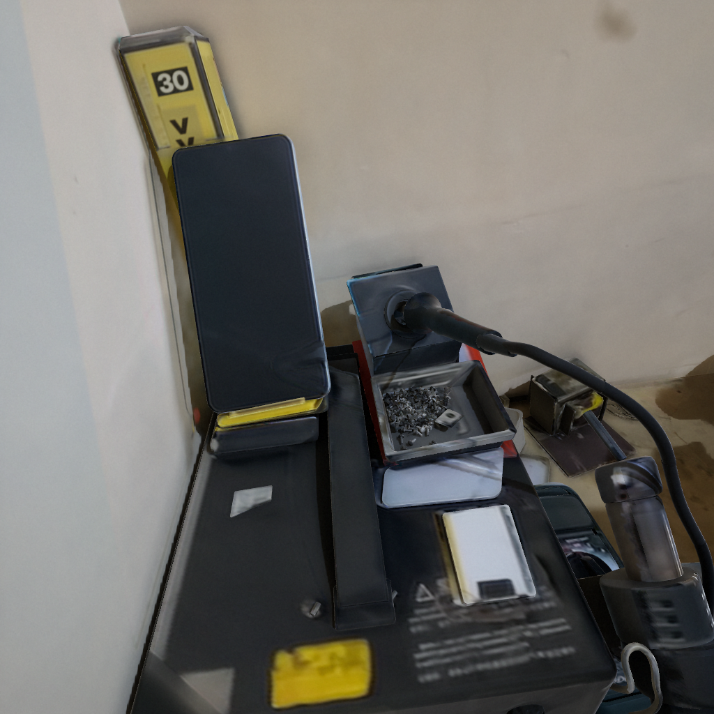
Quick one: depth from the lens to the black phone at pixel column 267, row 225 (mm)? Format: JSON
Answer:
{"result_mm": 293}
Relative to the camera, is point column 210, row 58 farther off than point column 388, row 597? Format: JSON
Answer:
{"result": true}
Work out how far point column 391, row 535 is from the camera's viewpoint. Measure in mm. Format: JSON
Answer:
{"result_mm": 238}
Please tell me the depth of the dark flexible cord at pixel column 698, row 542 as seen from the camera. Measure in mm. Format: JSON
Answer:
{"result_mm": 210}
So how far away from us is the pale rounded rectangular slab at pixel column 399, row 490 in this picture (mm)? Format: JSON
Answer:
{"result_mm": 258}
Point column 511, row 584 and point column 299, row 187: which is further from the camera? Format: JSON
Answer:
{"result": "point column 299, row 187"}
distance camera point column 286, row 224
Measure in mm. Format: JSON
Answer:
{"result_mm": 293}
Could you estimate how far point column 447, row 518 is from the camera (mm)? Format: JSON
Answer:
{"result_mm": 241}
